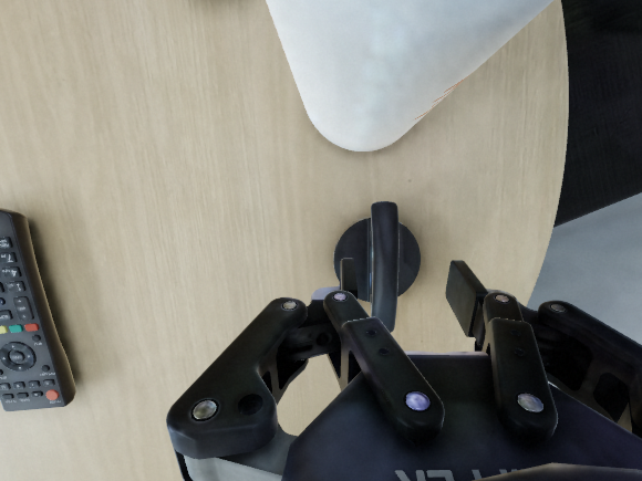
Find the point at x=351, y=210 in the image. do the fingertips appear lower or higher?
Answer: lower
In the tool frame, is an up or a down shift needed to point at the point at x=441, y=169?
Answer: up
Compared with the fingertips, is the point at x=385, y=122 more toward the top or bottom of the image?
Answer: top
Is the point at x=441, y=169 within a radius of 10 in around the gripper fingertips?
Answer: yep
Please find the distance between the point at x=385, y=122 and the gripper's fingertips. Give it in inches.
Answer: 2.9 in
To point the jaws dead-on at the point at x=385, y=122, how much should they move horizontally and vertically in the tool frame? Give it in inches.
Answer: left by 0.4 in and up by 2.9 in
